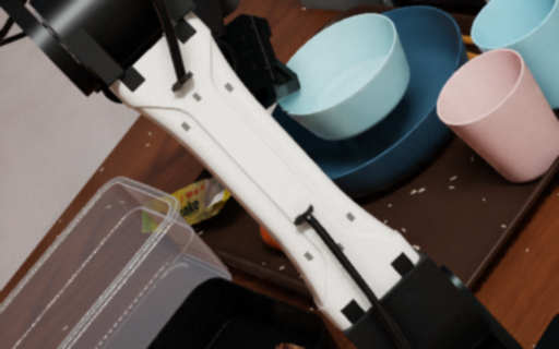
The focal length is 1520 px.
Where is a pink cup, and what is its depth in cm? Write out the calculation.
Location: (522, 141)
Opposite edges: (474, 150), (536, 82)
Size in the image = sqrt((536 - 474)**2 + (150 - 82)**2) = 92 px
Real size ~ 6.8 cm
Depth = focal length * real size / size in the image = 1520 * 6.8 / 92 = 112.3 cm
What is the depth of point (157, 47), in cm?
84.9
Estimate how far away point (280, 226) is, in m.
0.864
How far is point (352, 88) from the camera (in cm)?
132.2
